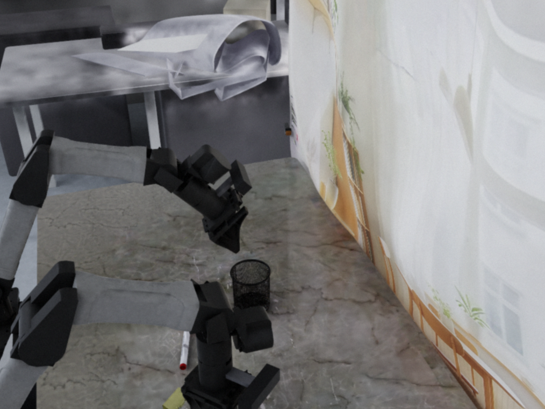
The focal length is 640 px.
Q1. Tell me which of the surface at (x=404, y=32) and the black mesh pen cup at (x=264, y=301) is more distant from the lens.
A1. the black mesh pen cup at (x=264, y=301)

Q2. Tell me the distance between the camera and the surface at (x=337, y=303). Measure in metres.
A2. about 1.47 m

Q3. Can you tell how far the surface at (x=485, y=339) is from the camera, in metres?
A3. about 1.09 m

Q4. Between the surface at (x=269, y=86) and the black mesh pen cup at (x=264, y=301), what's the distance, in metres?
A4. about 1.69 m

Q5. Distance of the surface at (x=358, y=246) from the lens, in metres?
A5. about 1.65 m

